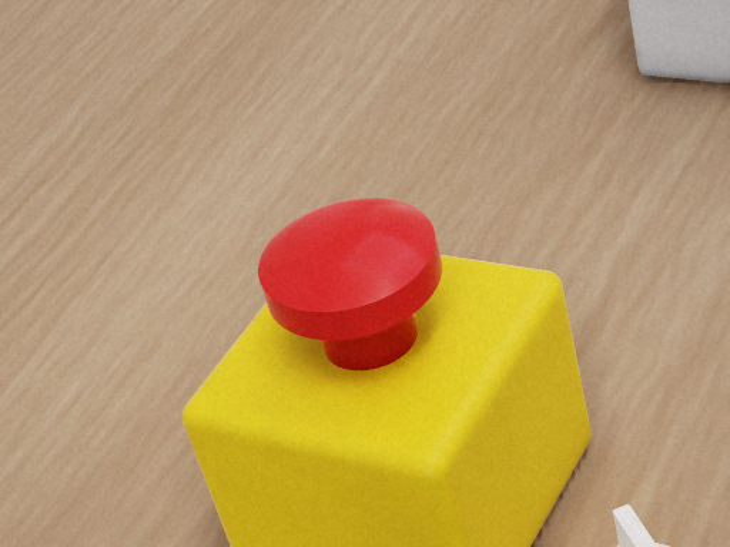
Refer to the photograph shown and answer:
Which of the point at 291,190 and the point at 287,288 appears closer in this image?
the point at 287,288

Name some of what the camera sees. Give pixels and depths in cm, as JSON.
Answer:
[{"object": "stop button", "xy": [335, 395], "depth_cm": 39.9}]

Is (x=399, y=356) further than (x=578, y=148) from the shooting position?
No

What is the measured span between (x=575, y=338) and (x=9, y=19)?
0.315m

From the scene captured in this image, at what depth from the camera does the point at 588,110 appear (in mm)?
565

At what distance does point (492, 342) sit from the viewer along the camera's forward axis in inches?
15.80

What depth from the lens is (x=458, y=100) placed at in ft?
1.921

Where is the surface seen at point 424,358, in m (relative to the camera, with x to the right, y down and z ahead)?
(0.013, 0.019, 0.402)

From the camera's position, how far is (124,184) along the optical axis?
0.590 metres

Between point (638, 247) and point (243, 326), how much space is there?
11.4cm

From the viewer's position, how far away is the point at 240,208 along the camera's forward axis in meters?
0.564

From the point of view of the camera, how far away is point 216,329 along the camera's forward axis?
51.9 cm

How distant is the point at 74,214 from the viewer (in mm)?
583

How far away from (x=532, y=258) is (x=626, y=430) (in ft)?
0.256

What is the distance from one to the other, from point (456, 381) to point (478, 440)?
1.4cm

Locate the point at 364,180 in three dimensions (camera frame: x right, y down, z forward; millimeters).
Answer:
(0, -29, 562)

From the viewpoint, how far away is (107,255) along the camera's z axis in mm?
560

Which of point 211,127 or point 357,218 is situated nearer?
point 357,218
